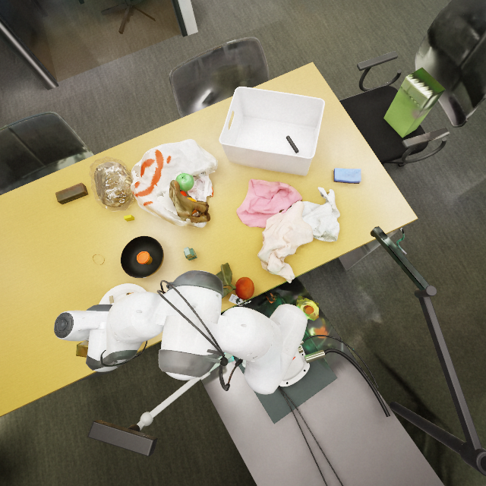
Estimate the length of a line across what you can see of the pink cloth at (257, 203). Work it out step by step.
Actual span ≈ 23.5 cm
Edge pixels: (239, 218), (284, 183)
Span in pixels = √((284 − 239)² + (218 − 183)²) = 57 px
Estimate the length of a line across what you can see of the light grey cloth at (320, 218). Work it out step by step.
Actual span ≈ 21.7 cm
Edge pixels: (319, 240), (322, 187)
Span in pixels = √((322 − 319)² + (240 − 187)²) = 53 px
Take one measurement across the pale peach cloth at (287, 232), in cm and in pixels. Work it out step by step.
Actual span ≈ 31.8 cm
Edge pixels: (269, 272), (302, 202)
Span in pixels = √((302 − 269)² + (272 − 202)²) = 77 px
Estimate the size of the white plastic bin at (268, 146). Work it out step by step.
Actual span ≈ 40.3 cm
Edge pixels: (225, 121), (318, 138)
Span in pixels = √((318 − 225)² + (138 − 121)²) = 95 px
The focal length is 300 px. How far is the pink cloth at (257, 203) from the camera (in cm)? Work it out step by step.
Depth = focal length × actual span ÷ span in pixels = 300 × 23.5 ÷ 57 = 123.7 cm
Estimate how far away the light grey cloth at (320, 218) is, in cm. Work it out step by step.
Depth = focal length × actual span ÷ span in pixels = 300 × 21.7 ÷ 53 = 122.8 cm
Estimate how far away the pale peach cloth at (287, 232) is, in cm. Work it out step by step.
Depth = focal length × actual span ÷ span in pixels = 300 × 31.8 ÷ 77 = 123.9 cm
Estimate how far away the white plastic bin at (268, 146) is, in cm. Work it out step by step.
Depth = focal length × actual span ÷ span in pixels = 300 × 40.3 ÷ 95 = 127.3 cm
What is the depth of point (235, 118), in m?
1.304
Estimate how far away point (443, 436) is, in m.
0.769
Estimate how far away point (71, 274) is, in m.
1.246
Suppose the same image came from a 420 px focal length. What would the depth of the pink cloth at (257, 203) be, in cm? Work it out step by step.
Depth = focal length × actual span ÷ span in pixels = 420 × 23.5 ÷ 57 = 173.2 cm
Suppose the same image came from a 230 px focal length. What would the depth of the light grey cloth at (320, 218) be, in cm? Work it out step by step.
Depth = focal length × actual span ÷ span in pixels = 230 × 21.7 ÷ 53 = 94.2 cm
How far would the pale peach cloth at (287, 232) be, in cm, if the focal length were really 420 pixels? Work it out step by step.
Depth = focal length × actual span ÷ span in pixels = 420 × 31.8 ÷ 77 = 173.5 cm
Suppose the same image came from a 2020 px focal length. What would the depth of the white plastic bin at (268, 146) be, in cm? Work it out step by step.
Depth = focal length × actual span ÷ span in pixels = 2020 × 40.3 ÷ 95 = 856.9 cm
